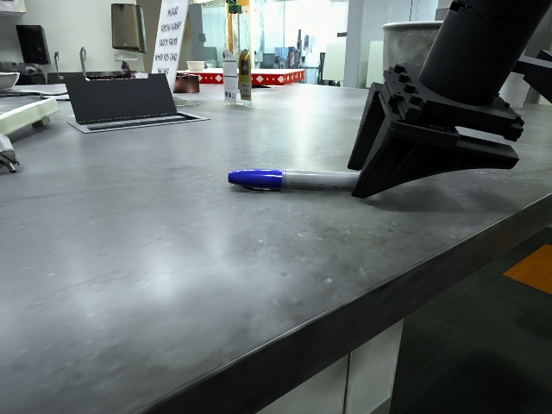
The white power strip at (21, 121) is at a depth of 22.3 inches.
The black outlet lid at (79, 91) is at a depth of 28.1 inches.
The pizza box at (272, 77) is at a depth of 60.1 inches.
